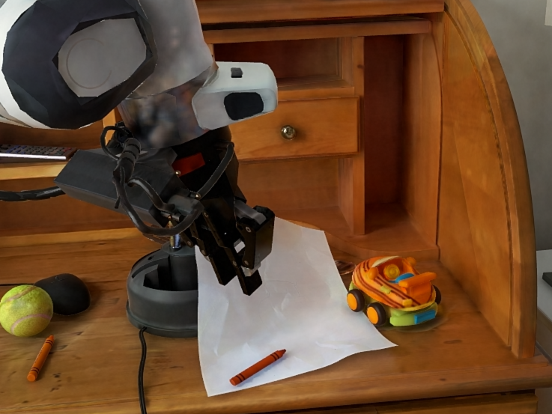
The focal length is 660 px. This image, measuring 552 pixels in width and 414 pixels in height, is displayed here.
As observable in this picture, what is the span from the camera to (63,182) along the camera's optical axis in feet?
1.768

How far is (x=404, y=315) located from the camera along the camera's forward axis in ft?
2.537

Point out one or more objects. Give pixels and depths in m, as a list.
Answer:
- orange toy car (420, 300): 0.772 m
- green tennis ball (25, 317): 0.780 m

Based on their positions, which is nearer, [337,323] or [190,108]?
[190,108]

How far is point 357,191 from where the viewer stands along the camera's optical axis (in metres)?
1.002

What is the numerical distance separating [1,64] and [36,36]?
0.095 ft

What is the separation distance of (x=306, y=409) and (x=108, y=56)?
1.490ft

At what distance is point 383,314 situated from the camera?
0.780m

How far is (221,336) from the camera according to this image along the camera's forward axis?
29.58 inches

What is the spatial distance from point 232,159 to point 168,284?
0.983 ft

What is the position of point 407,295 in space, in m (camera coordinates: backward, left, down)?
(-0.771, -0.153, 0.103)

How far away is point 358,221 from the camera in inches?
40.07

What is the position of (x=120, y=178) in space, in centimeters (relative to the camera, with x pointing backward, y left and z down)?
(-44.2, 10.4, -1.9)

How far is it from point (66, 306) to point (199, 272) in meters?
0.200

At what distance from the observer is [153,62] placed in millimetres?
474

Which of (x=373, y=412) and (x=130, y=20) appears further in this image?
(x=373, y=412)

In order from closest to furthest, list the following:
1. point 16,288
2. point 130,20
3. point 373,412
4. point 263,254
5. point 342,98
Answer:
1. point 130,20
2. point 263,254
3. point 373,412
4. point 16,288
5. point 342,98

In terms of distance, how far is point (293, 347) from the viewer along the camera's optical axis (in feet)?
2.480
